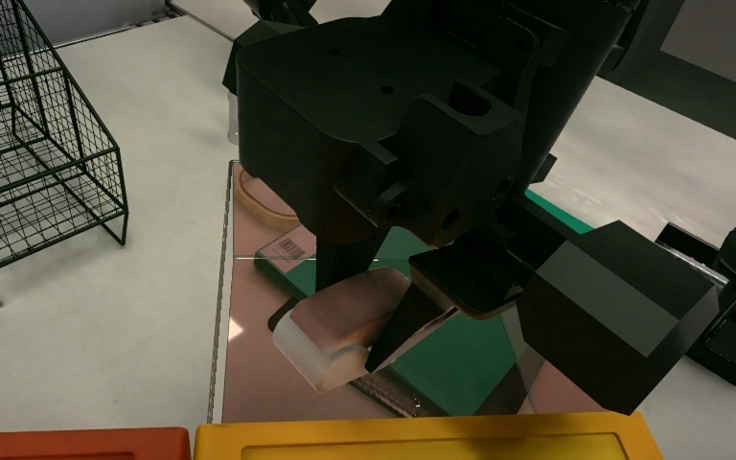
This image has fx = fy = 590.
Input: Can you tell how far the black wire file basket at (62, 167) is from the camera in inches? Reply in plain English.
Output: 18 inches, roughly.
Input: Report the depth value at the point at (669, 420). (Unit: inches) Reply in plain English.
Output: About 20 inches.
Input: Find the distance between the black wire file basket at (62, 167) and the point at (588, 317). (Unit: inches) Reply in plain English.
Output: My estimate is 17 inches.
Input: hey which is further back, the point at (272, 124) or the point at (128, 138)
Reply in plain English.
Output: That's the point at (128, 138).
